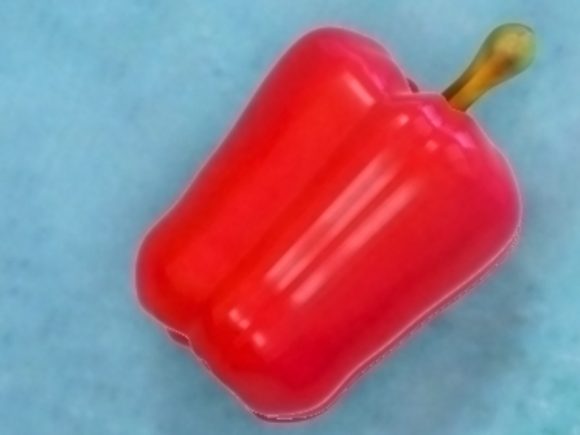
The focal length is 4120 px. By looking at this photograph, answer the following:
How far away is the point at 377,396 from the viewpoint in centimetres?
67.7

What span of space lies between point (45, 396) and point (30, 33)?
0.062 metres

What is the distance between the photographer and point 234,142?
650 millimetres

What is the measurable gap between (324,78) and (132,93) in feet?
0.182

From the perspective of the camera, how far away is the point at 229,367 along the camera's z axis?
0.642 m

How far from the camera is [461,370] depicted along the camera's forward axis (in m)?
0.676

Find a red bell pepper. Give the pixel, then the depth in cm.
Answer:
(266,240), 64.0 cm

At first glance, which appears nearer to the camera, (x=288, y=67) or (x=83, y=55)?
(x=288, y=67)

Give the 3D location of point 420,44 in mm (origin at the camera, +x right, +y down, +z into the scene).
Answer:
(22, -29, 691)

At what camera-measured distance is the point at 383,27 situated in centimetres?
69.2

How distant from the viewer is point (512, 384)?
0.674 meters

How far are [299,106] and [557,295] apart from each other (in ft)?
0.204

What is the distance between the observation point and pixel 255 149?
64.6 cm

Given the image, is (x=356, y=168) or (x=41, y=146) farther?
(x=41, y=146)

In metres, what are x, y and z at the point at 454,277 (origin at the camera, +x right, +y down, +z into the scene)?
(0.026, 0.009, 0.646)

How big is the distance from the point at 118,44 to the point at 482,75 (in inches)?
2.76

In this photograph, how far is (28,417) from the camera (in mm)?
676
